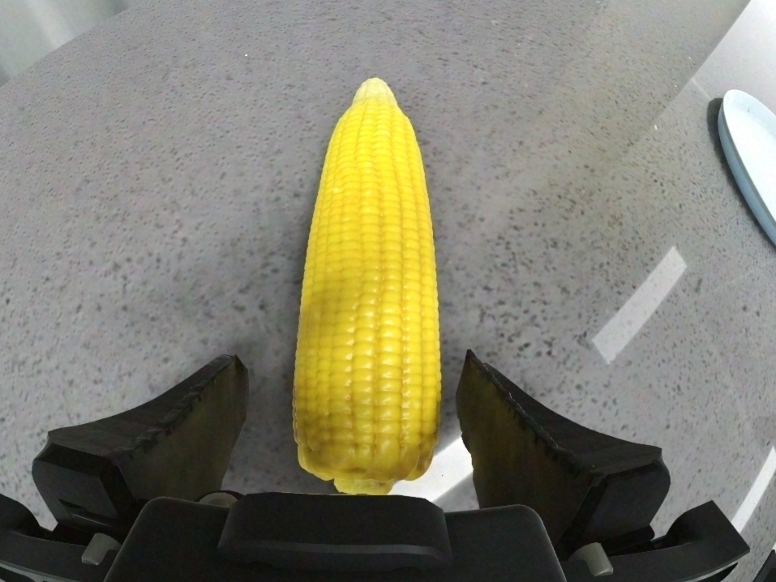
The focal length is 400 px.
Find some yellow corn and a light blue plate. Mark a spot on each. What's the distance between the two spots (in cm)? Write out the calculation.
Yellow corn: at (385, 341), depth ≈ 10.7 cm
Light blue plate: at (765, 186), depth ≈ 19.4 cm
Gap across the image ≈ 32.7 cm
Depth gap = 19.4 − 10.7 = 8.7 cm
Distance = √(gap across the image² + depth gap²) = √(32.7² + 8.7²) = 33.8 cm
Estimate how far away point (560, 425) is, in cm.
7.1
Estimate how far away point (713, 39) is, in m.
0.278
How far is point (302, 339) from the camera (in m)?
0.119
